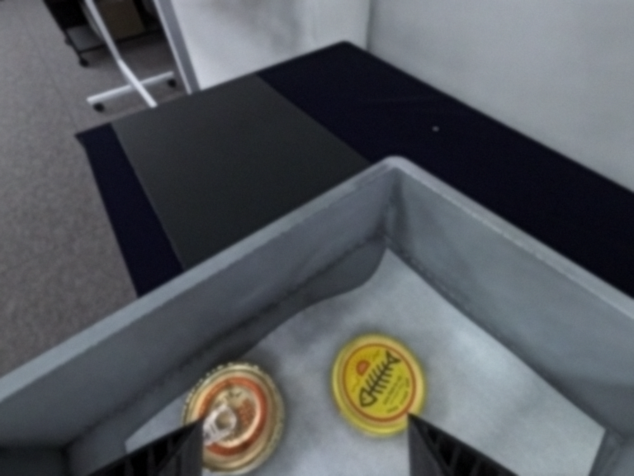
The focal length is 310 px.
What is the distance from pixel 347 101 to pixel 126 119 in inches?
15.74

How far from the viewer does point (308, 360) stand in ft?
0.951

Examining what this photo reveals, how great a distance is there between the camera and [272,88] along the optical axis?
60.4 cm

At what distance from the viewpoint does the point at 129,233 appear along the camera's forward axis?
1.310 ft

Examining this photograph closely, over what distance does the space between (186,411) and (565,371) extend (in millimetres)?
309

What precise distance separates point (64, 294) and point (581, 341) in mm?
1482

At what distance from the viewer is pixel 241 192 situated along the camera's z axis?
435 millimetres

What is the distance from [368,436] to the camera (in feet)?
0.828

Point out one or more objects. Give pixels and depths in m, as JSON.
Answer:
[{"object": "round yellow can", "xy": [385, 387], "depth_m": 0.244}]

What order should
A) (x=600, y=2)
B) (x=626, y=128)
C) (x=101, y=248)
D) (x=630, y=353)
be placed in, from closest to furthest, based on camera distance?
(x=630, y=353) → (x=600, y=2) → (x=626, y=128) → (x=101, y=248)

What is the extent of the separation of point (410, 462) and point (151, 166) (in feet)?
1.629

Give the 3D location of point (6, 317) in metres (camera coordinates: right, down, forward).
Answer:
(-1.116, 0.286, 1.115)

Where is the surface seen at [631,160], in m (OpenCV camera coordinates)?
(0.474, -0.116, 0.468)

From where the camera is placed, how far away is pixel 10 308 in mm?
1136

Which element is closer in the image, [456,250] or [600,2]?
[456,250]

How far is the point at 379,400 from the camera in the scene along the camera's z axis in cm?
23.9

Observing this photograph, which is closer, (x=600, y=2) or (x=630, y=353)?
(x=630, y=353)

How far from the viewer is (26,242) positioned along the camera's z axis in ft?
4.331
